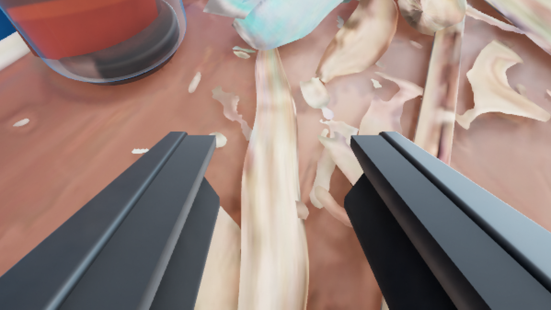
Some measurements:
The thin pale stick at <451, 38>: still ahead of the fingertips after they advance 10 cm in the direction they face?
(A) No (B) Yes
A
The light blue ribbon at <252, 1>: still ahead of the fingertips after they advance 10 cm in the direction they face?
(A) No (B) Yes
A
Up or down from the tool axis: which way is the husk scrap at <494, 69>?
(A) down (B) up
B
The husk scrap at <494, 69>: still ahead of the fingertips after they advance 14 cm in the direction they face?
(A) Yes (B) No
B
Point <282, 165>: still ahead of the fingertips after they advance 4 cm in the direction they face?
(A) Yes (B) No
B
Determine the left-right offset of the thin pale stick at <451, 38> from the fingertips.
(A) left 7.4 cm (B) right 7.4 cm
B
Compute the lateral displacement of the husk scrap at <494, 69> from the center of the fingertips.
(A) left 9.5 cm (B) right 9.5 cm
B
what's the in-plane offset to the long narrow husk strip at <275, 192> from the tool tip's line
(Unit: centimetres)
Left 0.2 cm and down 1.1 cm
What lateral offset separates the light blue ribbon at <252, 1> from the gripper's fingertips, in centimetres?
Left 0.9 cm
